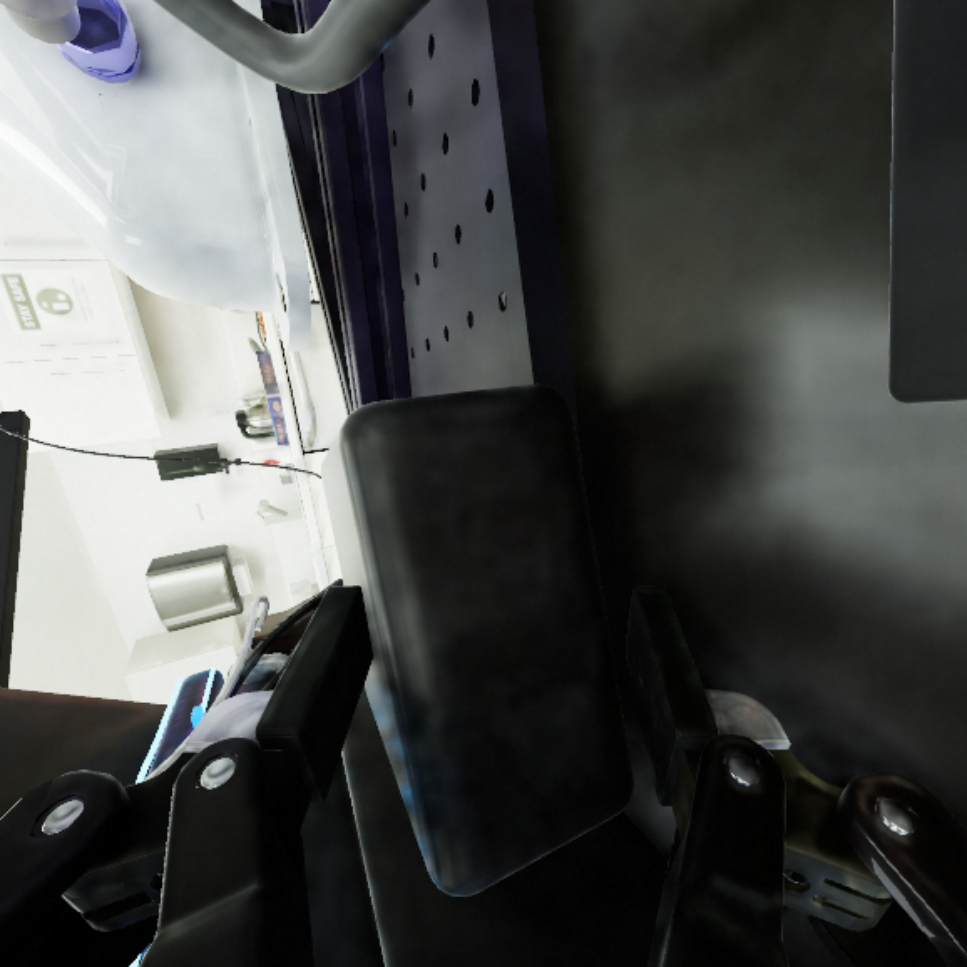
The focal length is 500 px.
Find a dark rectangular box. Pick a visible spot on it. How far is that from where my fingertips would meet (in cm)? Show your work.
Where the fingertips would meet: pixel (498, 603), depth ≈ 12.1 cm
Dark rectangular box: pixel (450, 661), depth ≈ 9.3 cm
Ahead = object depth - fingertip depth = 9.3 - 12.1 = -2.8 cm
Right of the fingertips ≈ -0.8 cm
Down from the fingertips ≈ 0.6 cm
Straight-line distance = √(ahead² + right² + down²) = √((-2.8)² + (-0.8)² + 0.6²) = 3.0 cm
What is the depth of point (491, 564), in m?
0.10
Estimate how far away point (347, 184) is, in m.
0.19
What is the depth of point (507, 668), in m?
0.10
